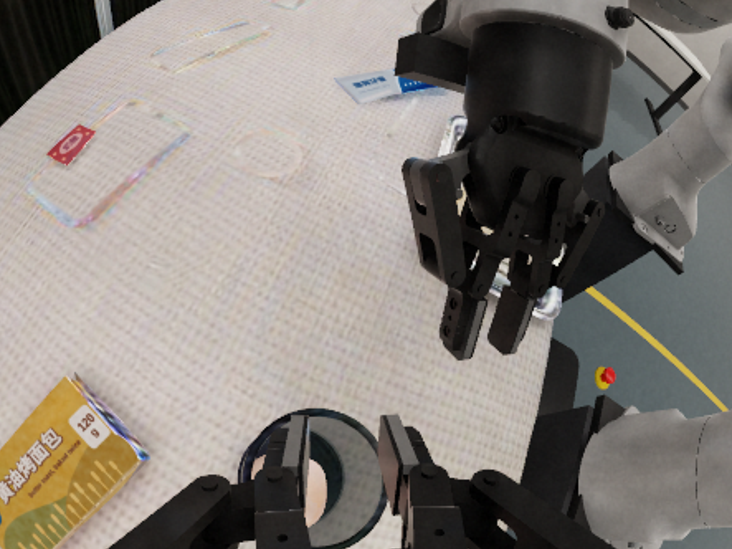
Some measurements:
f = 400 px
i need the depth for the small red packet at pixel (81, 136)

Roughly 34 centimeters.

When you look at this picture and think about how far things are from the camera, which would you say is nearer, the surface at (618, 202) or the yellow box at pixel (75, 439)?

The yellow box at pixel (75, 439).

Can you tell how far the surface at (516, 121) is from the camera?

Roughly 16 centimeters.

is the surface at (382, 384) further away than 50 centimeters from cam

Nope.

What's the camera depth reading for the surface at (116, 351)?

Roughly 28 centimeters.

